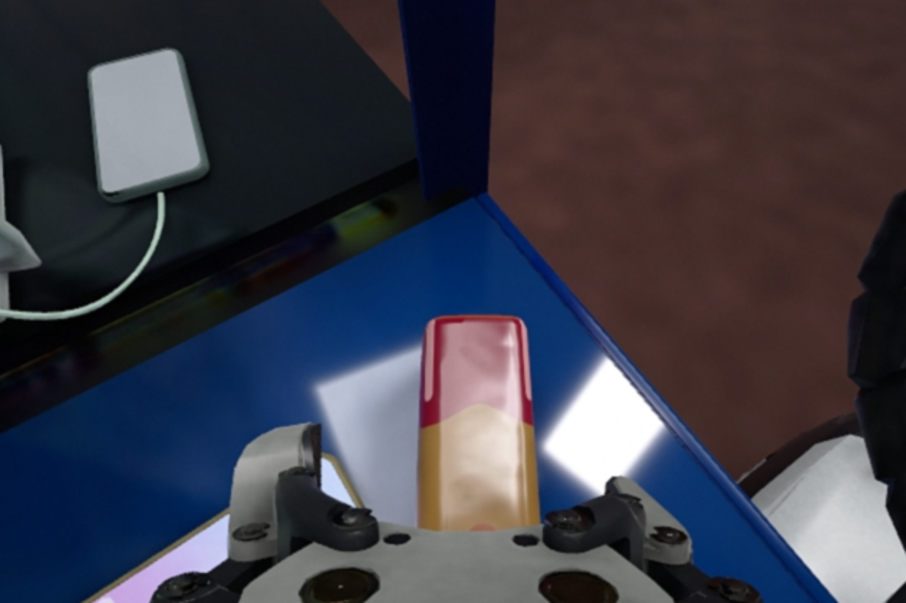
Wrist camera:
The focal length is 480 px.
Seen from the camera, the surface at <158, 81> lies at a depth of 39 cm.
Measured from the fingertips in the gripper frame, the phone located at <129, 152> lies 25 cm left, 19 cm up and 18 cm forward.
Seen from the wrist camera, the surface at <117, 201> sits off the gripper axis vertically, at 15 cm up.
